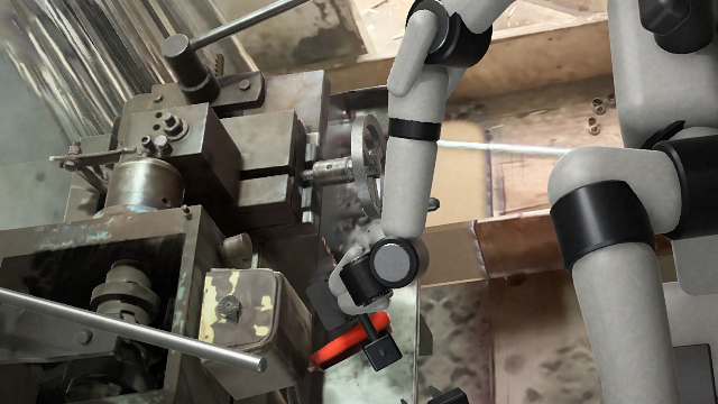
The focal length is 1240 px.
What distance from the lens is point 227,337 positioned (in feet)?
4.360

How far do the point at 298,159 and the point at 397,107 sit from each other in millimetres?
197

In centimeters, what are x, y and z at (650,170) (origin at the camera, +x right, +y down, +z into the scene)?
(27.0, -3.0, 115.2)

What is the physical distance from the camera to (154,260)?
4.703 ft

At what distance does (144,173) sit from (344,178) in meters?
0.265

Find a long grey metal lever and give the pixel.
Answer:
(127, 329)

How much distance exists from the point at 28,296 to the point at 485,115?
5.081ft

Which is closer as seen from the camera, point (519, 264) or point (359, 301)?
point (359, 301)

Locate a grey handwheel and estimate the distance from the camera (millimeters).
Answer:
(367,171), 1589 millimeters

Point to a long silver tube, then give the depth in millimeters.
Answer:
(448, 144), 2627 millimeters

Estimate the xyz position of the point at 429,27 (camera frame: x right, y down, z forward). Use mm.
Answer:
(80, -199, 1415)

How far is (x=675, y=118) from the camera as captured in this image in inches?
47.30

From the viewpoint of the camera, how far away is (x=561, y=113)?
2597 mm

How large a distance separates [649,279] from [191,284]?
1.633ft

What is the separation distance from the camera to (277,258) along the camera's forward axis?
1.663m

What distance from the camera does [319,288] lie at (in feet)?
5.417

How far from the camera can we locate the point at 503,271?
241.5cm

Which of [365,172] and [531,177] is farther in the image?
[531,177]

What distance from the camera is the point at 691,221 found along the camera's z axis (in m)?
1.154

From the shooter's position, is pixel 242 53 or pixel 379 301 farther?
pixel 242 53
